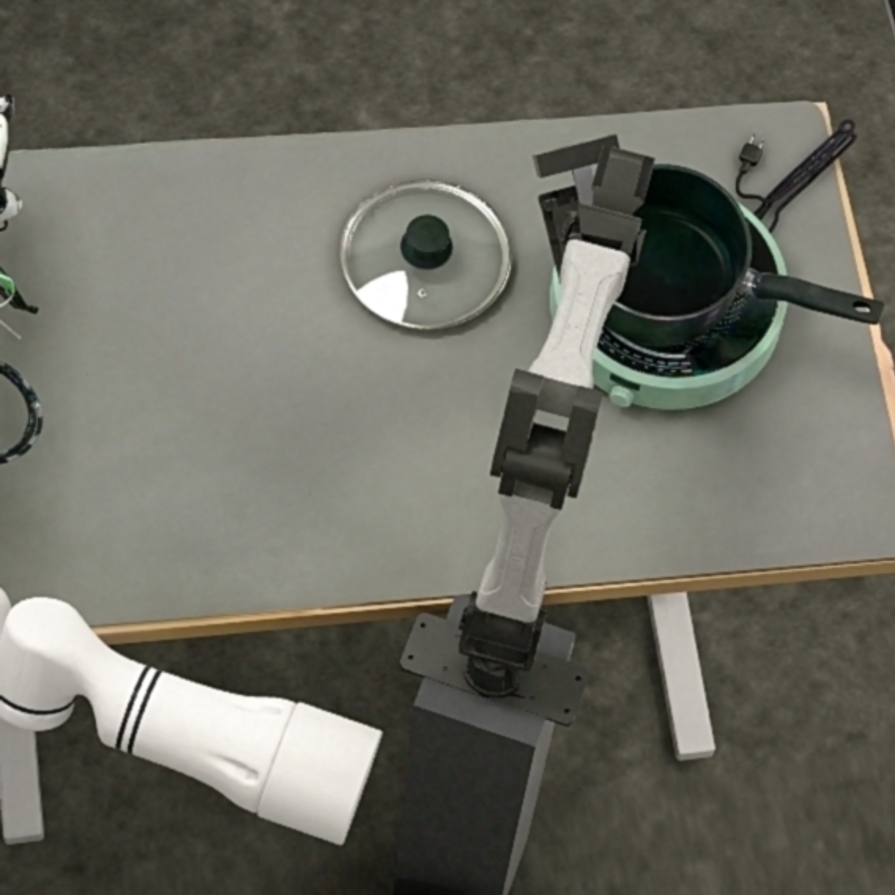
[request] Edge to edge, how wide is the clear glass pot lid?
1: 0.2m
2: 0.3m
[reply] 1
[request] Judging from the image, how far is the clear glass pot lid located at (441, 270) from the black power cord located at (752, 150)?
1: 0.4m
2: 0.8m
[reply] 1
